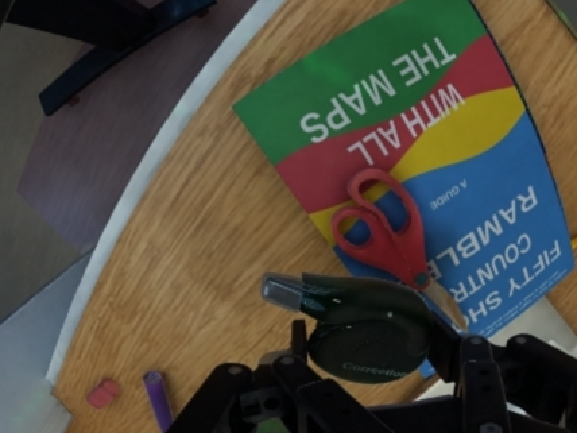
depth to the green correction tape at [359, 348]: 13.6 centimeters
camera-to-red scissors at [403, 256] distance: 18.3 centimeters
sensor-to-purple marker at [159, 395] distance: 25.8 centimeters
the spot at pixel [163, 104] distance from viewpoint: 89.9 centimeters
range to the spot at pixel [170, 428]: 7.3 centimeters
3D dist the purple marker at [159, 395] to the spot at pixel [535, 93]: 40.3 centimeters
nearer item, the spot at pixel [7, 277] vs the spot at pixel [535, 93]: the spot at pixel [535, 93]
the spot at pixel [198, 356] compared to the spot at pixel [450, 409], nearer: the spot at pixel [450, 409]
